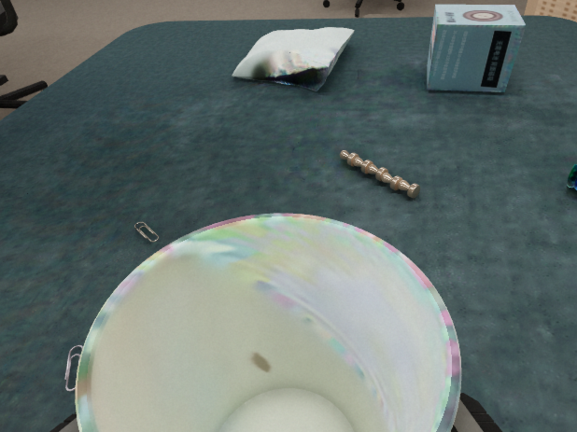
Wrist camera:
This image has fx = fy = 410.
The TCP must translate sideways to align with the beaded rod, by 1.7 inches to the right.
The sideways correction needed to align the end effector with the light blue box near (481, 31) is 6.5 inches to the right.
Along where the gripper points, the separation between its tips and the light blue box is 12.5 inches.
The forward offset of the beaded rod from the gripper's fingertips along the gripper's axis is 9.5 inches.
